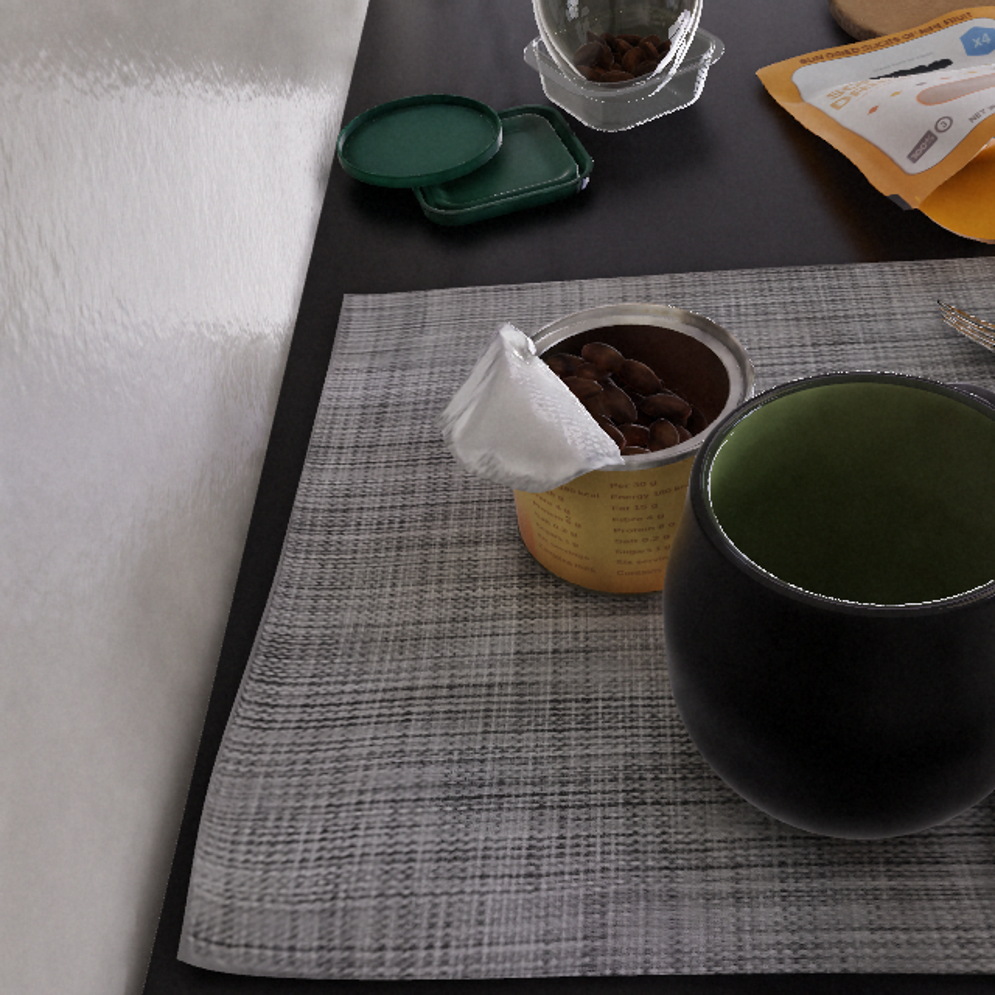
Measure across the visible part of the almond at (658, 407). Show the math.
Real size: about 1.7 cm
Endpoints: (640, 407), (689, 407)
Size in the image = 689 - 640 = 49 px
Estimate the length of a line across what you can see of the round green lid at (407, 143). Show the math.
Real size: about 8.6 cm
Endpoints: (339, 157), (500, 124)
Size in the image = sqrt((500 - 339)^2 + (157 - 124)^2) = 164 px
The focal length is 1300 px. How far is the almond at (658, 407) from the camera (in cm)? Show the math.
Depth = focal length * real size / size in the image = 1300 * 1.7 / 49 = 45.1 cm
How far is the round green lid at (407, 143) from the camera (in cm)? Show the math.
Depth = focal length * real size / size in the image = 1300 * 8.6 / 164 = 68.2 cm
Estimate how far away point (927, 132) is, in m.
0.581
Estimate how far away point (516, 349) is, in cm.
44.0
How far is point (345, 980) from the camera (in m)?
0.361
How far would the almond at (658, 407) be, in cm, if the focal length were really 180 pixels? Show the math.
Depth = focal length * real size / size in the image = 180 * 1.7 / 49 = 6.2 cm
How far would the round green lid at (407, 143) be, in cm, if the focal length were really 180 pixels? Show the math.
Depth = focal length * real size / size in the image = 180 * 8.6 / 164 = 9.4 cm
